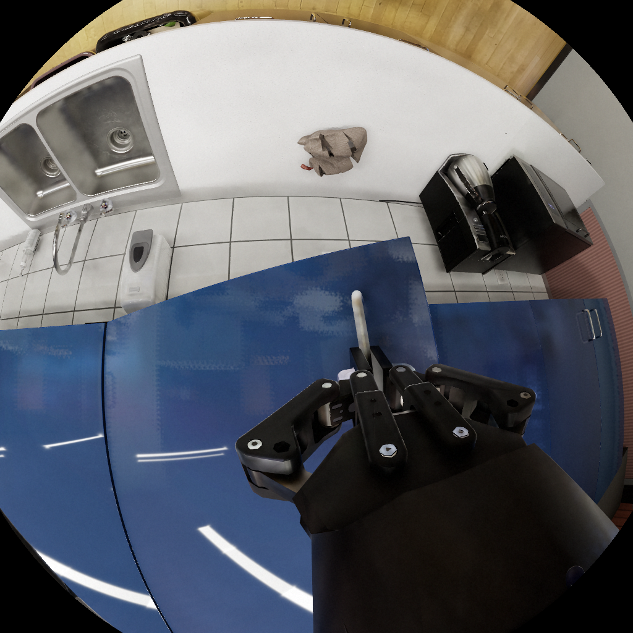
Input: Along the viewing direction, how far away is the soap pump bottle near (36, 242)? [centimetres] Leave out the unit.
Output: 60.6
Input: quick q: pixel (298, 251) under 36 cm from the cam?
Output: no
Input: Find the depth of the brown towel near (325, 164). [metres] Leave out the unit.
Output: 0.679
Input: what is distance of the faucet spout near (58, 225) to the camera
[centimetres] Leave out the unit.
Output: 43.0
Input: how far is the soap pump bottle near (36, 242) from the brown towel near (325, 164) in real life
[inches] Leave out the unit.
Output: 50.7
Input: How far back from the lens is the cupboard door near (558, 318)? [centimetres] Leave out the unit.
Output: 48.5
